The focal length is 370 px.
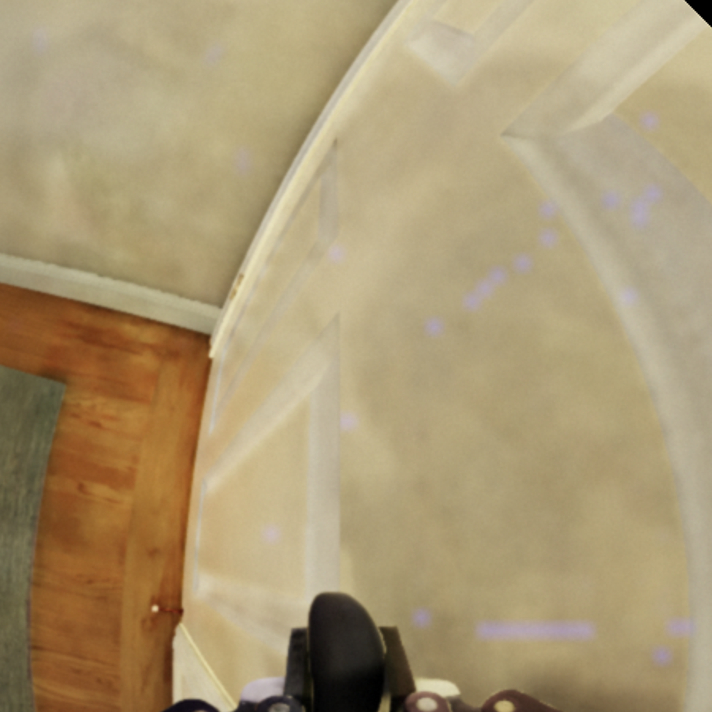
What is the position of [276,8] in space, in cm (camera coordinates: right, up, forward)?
(-11.5, 59.3, 41.3)

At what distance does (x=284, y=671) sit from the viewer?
0.193 meters

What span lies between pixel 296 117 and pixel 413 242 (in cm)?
57.7

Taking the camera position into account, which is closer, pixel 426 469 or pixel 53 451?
pixel 426 469

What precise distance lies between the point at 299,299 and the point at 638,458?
351 mm

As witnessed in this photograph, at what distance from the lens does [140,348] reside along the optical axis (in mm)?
995

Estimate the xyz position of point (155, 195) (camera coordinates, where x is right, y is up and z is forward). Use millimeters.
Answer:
(-451, 386, 707)

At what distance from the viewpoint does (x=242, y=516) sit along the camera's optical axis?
371mm

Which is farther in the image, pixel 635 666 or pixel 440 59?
pixel 440 59

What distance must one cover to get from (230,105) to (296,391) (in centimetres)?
59.1

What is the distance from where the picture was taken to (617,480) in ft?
0.260

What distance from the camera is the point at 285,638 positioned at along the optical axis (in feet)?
0.728

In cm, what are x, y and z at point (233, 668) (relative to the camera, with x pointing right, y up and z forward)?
(-13.0, -34.2, 28.1)

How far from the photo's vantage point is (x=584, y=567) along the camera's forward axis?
3.04 inches

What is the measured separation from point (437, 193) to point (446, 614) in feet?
0.702

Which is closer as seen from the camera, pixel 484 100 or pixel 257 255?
pixel 484 100

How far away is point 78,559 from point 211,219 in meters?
0.912

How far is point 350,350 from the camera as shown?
247mm

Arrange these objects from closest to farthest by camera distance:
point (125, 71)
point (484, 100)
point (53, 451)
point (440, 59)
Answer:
point (484, 100)
point (440, 59)
point (125, 71)
point (53, 451)

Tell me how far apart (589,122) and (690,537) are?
0.525 feet

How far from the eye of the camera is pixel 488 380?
0.443 ft

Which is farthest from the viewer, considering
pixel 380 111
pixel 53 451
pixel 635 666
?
pixel 53 451

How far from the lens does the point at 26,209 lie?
0.632 m
